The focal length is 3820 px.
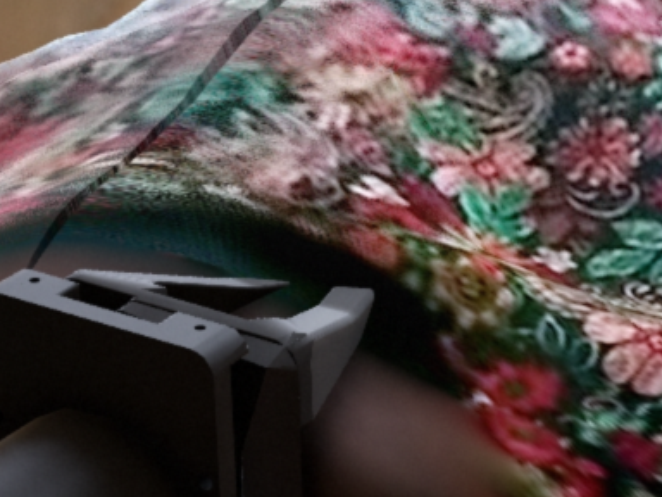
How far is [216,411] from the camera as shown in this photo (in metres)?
0.802

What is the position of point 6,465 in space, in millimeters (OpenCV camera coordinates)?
(-68, 46, 803)

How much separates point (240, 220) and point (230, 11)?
0.140 meters

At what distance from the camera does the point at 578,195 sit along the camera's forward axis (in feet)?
3.106

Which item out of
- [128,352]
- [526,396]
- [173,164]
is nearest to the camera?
[128,352]

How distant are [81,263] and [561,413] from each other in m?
0.120

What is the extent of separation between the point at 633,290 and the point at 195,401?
153mm

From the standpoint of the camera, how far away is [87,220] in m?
0.909

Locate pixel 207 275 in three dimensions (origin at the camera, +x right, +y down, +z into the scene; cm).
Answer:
(-2.9, 0.6, 88.7)

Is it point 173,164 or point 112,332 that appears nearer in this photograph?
point 112,332

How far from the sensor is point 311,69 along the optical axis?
97.6 cm

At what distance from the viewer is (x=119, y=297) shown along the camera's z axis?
2.779 ft

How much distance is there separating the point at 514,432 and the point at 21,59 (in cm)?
34.7

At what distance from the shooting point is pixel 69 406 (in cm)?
82.7

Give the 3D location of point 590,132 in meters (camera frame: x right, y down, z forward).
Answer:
(0.065, -0.029, 0.964)

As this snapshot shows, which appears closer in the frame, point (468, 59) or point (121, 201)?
point (121, 201)

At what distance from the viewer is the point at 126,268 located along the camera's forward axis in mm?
890

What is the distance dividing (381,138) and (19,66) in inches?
9.13

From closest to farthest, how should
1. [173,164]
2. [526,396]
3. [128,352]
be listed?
[128,352] < [526,396] < [173,164]

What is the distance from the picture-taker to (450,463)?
2.761 ft

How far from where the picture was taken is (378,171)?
935mm

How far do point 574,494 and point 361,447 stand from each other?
0.159ft

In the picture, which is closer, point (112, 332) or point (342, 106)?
point (112, 332)
